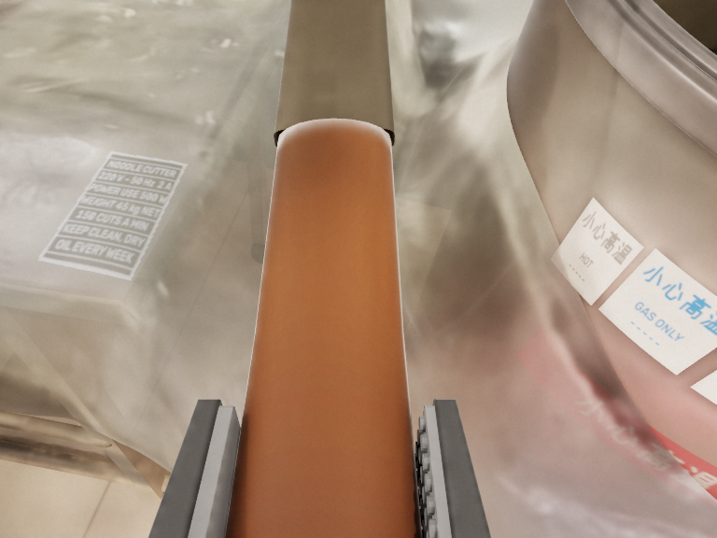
I need to know which of the spot at pixel (346, 212) and the spot at pixel (581, 173) is farther from the camera. Answer in a sentence. Answer: The spot at pixel (581, 173) is deeper.
Say whether the spot at pixel (558, 111) sits closer to the lens than the spot at pixel (470, 524) does. Write 1 for yes and 0 for no. Answer: 0
Are the camera and the spot at pixel (540, 189) separated by more than 80 centimeters? Write 1 for yes and 0 for no. Answer: 0
Give me the range from the camera to the spot at pixel (63, 491). Tell me briefly. Answer: About 81.8 centimeters from the camera.
Check: the spot at pixel (93, 455) nearer than 50 centimeters to camera? Write 1 for yes and 0 for no. Answer: 0
